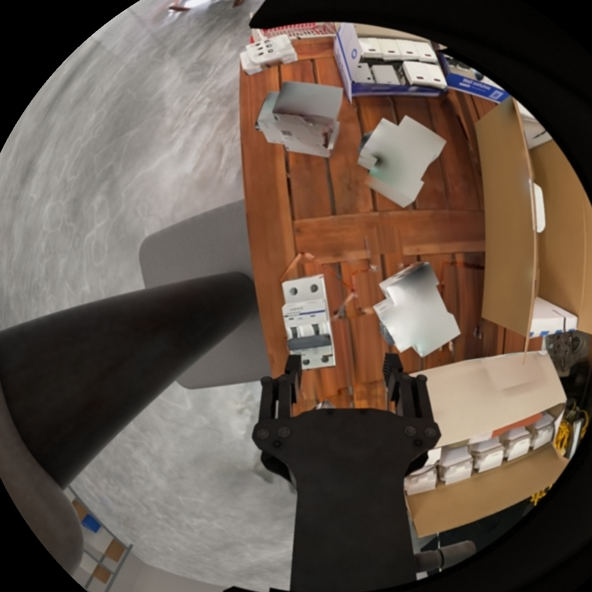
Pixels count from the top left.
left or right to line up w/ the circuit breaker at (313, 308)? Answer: left
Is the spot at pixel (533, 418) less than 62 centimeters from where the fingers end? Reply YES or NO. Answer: YES
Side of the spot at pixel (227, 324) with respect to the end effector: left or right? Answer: left
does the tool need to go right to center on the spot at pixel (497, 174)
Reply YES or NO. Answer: YES
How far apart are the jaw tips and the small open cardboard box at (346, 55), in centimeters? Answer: 32.7 centimeters
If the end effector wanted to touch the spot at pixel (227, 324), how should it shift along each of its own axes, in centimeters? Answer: left by 18.5 centimeters / down by 9.8 centimeters / forward by 21.1 centimeters
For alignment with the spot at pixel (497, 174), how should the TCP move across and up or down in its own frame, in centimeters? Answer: right by 19.2 centimeters / up by 15.3 centimeters
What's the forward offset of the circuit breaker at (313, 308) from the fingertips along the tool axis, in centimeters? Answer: 6.0 centimeters
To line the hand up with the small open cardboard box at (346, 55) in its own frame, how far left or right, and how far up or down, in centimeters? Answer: right by 0.8 centimeters / up by 28.5 centimeters
